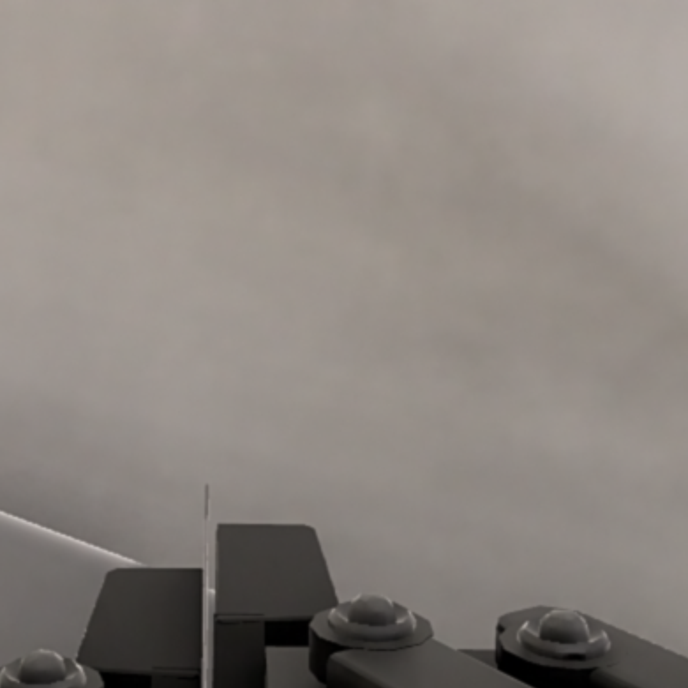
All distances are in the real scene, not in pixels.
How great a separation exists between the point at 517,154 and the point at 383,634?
0.089 meters

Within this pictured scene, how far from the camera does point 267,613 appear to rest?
0.305ft

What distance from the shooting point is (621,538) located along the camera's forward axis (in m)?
0.170

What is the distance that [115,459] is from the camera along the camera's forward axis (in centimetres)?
20.3

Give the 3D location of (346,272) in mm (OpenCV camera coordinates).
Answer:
(0, -8, 176)

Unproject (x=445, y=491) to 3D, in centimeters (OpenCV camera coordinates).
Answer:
(1.2, 1.7, 17.9)

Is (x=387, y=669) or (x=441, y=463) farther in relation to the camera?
(x=441, y=463)

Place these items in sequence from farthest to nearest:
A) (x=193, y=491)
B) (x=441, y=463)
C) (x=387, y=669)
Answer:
(x=193, y=491)
(x=441, y=463)
(x=387, y=669)

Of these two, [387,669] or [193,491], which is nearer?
[387,669]

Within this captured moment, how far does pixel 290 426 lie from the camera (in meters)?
0.187

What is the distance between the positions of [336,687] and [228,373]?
112 millimetres

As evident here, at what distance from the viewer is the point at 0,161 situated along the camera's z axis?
0.196 m

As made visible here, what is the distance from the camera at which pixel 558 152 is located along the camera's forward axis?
6.24 inches

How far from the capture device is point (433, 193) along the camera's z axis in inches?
6.57

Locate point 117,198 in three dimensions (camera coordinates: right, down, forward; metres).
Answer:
(-0.029, -0.019, 0.188)

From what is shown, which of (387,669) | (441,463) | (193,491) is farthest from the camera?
(193,491)

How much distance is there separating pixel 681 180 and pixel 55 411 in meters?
0.095

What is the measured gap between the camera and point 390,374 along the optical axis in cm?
17.7

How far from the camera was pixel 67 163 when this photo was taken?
0.625ft

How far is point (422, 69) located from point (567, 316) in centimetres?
3.1

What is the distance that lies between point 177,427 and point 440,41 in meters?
0.065

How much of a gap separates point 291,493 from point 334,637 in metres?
0.109

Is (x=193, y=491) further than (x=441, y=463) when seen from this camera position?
Yes
